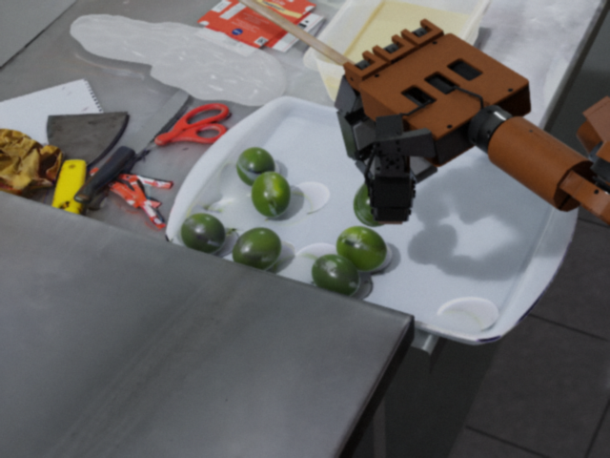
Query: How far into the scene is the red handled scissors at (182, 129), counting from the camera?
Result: The depth is 4.9 feet.
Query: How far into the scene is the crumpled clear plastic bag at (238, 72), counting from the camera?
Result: The depth is 5.0 feet.
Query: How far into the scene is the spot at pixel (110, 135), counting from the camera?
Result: The depth is 4.9 feet.
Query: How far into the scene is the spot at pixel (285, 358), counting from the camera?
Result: The depth is 3.8 feet.
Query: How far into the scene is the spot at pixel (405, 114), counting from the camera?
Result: The depth is 3.4 feet.
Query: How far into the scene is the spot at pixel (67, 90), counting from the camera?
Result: The depth is 5.2 feet.
